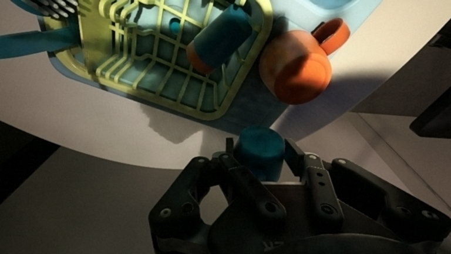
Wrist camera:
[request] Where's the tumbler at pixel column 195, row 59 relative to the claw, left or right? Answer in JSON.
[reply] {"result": "left"}
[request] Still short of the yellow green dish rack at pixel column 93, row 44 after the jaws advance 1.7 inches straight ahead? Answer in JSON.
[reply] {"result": false}
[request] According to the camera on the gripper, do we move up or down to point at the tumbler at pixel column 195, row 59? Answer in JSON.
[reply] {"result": "up"}
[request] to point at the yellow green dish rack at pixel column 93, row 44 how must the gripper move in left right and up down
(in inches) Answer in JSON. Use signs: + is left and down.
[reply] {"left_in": 6.6, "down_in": -4.0}
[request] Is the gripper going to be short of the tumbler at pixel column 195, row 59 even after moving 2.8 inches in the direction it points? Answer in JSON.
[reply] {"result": false}
